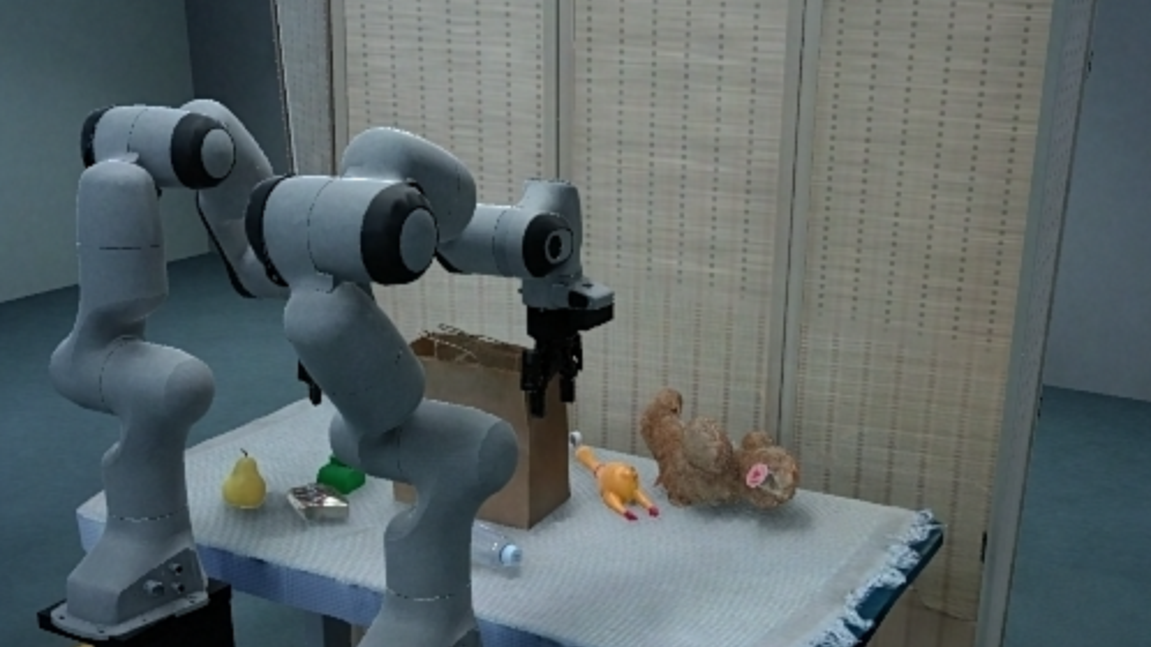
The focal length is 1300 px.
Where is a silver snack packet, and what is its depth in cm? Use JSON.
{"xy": [306, 502], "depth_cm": 222.9}
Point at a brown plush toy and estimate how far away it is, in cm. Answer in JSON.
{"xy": [726, 467], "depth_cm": 231.7}
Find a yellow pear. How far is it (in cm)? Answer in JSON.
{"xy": [241, 481], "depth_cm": 225.3}
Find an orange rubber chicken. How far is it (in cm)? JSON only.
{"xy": [613, 484], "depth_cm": 235.4}
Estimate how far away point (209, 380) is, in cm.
180.1
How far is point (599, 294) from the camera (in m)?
1.84
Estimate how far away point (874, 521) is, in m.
2.34
